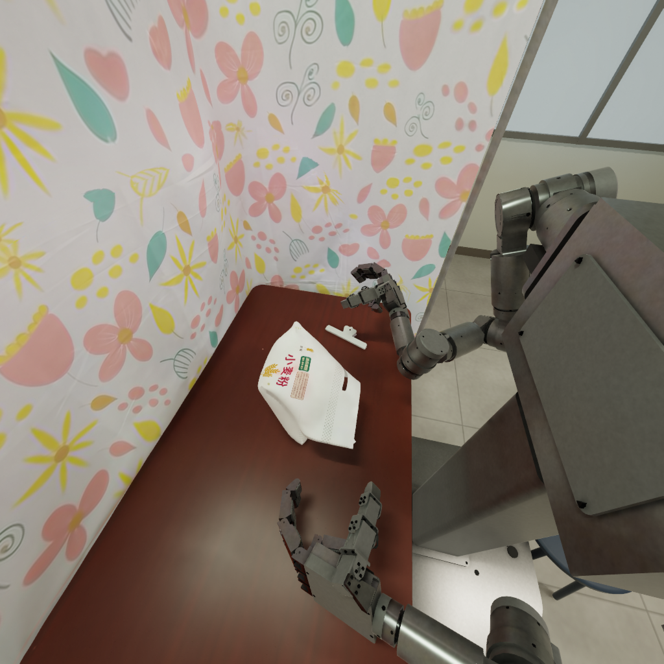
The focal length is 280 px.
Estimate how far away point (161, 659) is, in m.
0.435
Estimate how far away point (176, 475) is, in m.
0.612
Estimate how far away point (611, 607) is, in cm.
103.5
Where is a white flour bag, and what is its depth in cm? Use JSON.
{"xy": [312, 383], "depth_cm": 59.8}
